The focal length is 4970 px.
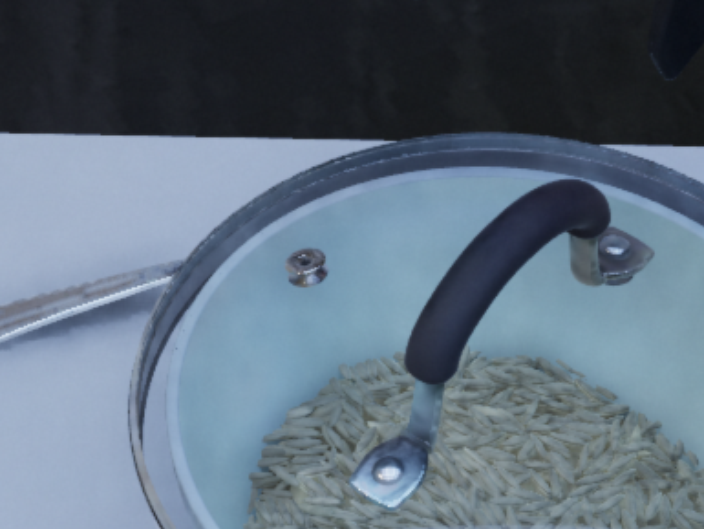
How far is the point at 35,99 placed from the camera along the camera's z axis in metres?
2.162

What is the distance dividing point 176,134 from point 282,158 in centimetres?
87.2

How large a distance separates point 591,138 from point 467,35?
8.1 centimetres

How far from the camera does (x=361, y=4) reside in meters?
2.206

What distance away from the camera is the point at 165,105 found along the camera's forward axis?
7.091ft

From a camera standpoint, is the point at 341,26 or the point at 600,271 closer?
the point at 600,271

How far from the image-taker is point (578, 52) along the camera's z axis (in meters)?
2.188

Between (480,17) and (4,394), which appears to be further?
(480,17)

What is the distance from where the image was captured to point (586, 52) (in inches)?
86.15

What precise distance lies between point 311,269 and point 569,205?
0.075 meters

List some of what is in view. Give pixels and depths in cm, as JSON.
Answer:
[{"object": "glass pot lid", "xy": [366, 478], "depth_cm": 108.8}]

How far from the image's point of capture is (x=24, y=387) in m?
1.225

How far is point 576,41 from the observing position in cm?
219.3

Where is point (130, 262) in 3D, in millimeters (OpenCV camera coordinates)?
(-56, 0, 1254)

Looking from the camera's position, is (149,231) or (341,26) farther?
(341,26)

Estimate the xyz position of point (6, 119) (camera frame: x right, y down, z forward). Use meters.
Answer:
(-0.150, -0.063, 2.153)

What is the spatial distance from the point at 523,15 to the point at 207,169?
93.7 centimetres

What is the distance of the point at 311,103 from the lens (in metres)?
2.164
